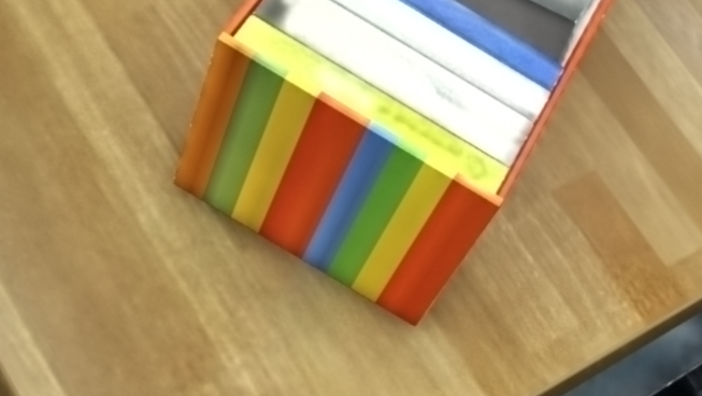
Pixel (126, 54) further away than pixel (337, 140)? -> Yep
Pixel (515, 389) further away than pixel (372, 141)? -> Yep
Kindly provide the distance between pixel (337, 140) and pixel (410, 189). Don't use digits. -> Three centimetres
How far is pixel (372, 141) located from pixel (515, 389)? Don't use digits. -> Thirteen centimetres
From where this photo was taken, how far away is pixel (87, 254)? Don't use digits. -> Forty-nine centimetres
